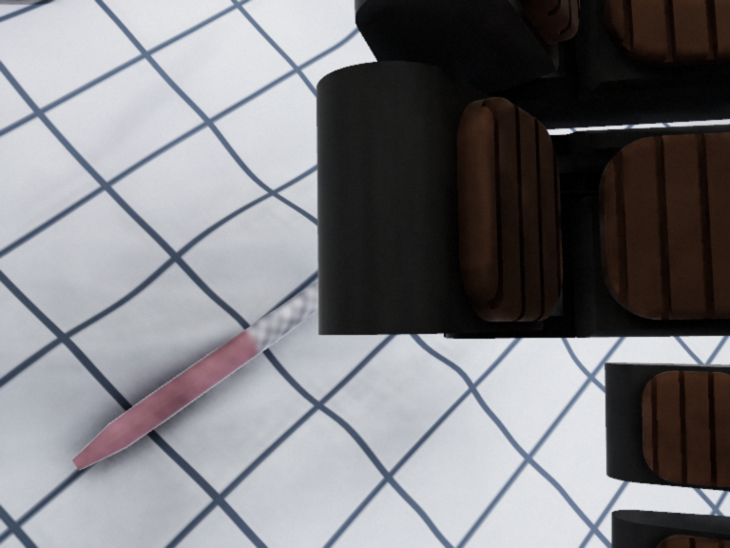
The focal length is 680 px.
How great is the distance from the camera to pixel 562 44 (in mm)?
70

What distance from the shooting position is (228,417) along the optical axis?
23.2 cm

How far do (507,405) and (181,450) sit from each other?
4.83 inches

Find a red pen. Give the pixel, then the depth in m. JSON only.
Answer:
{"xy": [117, 433], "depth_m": 0.211}

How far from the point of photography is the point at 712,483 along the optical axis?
0.350ft

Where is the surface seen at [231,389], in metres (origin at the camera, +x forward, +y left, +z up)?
(0.236, 0.046, -0.040)

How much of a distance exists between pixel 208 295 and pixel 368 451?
78 mm

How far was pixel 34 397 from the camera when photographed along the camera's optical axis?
209mm

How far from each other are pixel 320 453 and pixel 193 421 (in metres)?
0.044

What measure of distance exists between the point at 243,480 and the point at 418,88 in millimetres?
193

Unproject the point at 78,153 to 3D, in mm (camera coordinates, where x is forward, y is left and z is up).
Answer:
(245, 103, 43)

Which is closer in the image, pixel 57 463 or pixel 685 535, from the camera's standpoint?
pixel 685 535

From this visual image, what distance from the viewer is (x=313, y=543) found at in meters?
0.224

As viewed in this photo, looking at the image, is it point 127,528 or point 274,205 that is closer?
point 127,528

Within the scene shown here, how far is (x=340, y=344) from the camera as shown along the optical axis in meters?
0.252

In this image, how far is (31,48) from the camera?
0.816 feet

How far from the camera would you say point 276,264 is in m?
0.245

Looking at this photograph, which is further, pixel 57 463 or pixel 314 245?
pixel 314 245
